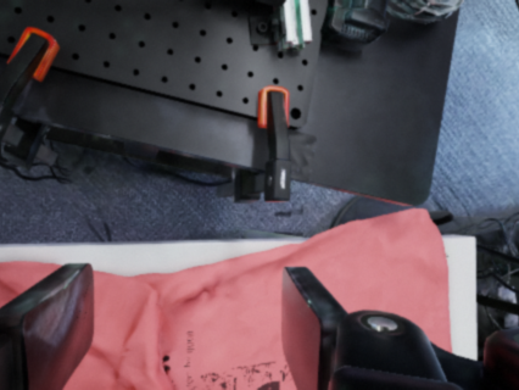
**Question:** How far is the point at [390, 173] from my fingertips (cm)?
**Answer:** Something like 36 centimeters.

**Question:** What is the remaining forward travel for the fingers to reach the point at [388, 283] (cm)?
**Answer:** 34 centimeters forward.

**Question:** How far is the point at [257, 363] from the fingertips, broken down into sideways, up-down and forward-back (cm)?
**Answer:** The move is 5 centimeters to the right, 18 centimeters down and 30 centimeters forward.

**Question:** Where is the point at [388, 283] left-right relative to the gripper fingers, and how far (cm)?
**Answer:** About 21 centimeters to the right.

